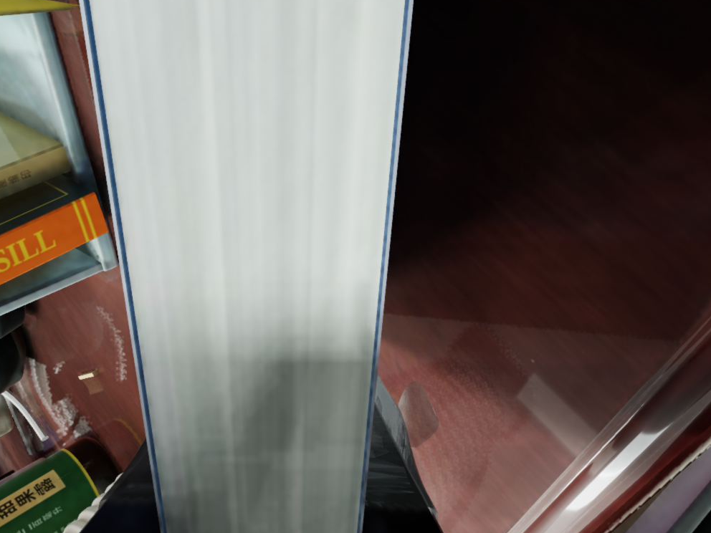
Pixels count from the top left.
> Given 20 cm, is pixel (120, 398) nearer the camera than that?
no
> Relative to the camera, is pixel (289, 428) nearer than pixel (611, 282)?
yes
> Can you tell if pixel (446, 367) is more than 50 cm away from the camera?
no
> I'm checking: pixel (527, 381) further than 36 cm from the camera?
no
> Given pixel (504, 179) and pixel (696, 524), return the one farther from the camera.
pixel (696, 524)
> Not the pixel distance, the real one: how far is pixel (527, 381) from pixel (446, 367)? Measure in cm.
2.9 cm
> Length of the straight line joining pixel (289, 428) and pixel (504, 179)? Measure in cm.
13.7 cm
